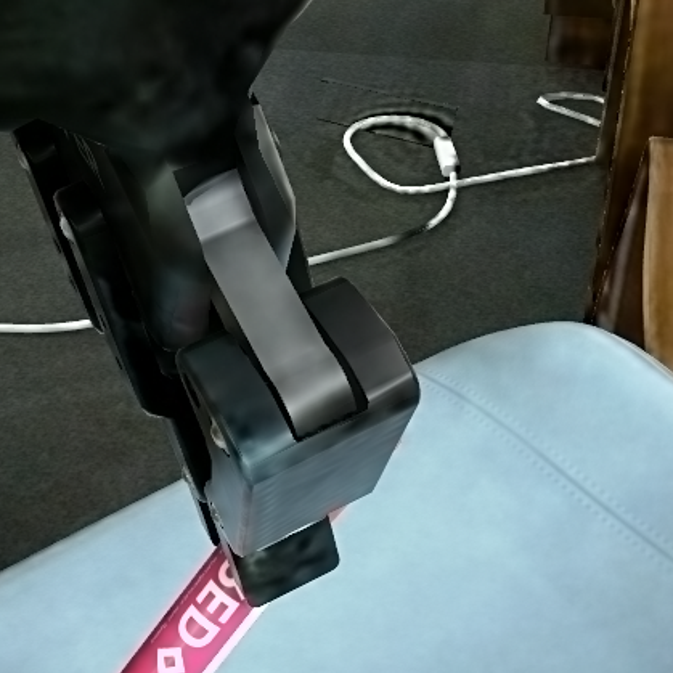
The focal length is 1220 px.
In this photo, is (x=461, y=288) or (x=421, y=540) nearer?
(x=421, y=540)

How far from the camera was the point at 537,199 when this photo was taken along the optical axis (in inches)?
74.49

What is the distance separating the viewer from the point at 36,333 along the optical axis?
1623 mm

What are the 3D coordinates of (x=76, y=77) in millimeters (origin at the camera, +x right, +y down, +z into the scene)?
(-32, -32, 152)

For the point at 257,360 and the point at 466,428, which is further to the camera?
the point at 466,428

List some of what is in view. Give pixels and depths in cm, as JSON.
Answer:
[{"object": "marker", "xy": [191, 625], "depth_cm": 26.1}]

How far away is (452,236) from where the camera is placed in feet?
5.940

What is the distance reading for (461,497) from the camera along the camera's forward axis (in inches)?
20.58

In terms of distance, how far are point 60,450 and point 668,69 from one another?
0.805 metres

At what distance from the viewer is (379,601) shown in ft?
1.591

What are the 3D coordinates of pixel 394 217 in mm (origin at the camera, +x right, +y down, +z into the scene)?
(86, -177, 1852)

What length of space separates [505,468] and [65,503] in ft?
3.069

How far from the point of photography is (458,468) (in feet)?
1.751

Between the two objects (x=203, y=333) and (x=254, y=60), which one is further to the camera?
(x=203, y=333)

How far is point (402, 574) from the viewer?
0.495m

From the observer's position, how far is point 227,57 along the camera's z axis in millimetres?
158

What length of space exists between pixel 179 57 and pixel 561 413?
401 millimetres

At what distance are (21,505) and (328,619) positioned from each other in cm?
96.1
